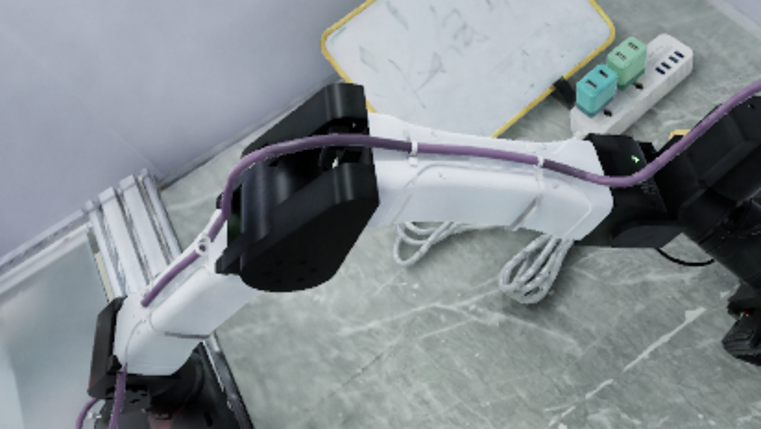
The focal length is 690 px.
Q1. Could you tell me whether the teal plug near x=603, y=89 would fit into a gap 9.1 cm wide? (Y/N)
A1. Y

